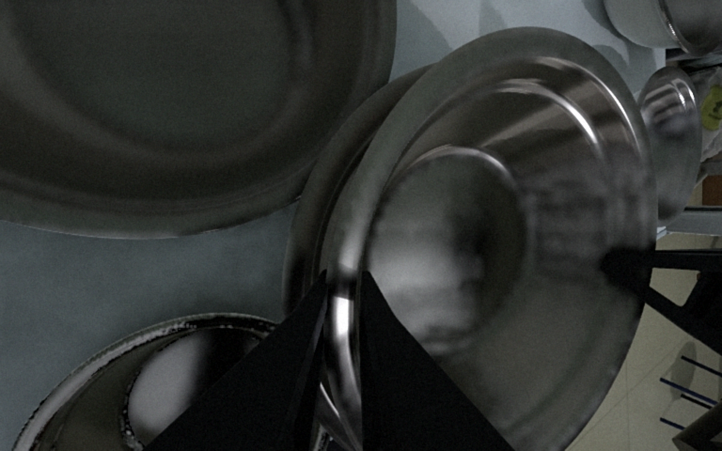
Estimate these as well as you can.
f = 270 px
pixel (707, 439) depth estimate	319 mm.
depth excess of pixel (718, 171) over pixel (146, 124)	499 mm.
pixel (646, 213) observed depth	187 mm.
